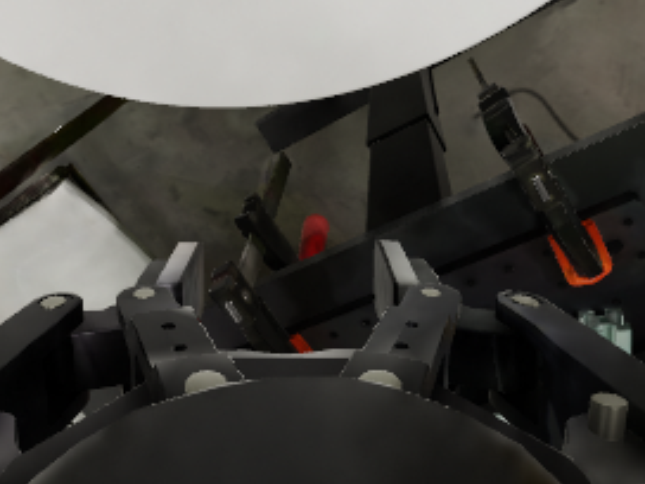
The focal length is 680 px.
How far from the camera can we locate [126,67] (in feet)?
1.85

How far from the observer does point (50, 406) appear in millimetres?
144

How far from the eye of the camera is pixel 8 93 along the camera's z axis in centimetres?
133.6

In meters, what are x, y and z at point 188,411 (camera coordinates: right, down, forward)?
(-0.013, 0.016, 0.065)

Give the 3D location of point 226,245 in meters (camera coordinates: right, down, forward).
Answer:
(-0.216, -0.001, 1.459)

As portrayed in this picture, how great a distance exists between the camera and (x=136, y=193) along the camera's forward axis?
141.9cm

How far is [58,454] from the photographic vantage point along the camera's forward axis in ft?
0.33

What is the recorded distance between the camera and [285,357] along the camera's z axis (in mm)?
128

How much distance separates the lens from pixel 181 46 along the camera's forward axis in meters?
0.55

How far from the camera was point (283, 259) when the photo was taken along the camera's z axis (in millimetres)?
530

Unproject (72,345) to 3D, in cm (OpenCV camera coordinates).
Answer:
(-5.4, 2.1, 14.4)

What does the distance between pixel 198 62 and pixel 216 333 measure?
0.744 ft

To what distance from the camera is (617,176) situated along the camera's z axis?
421 mm
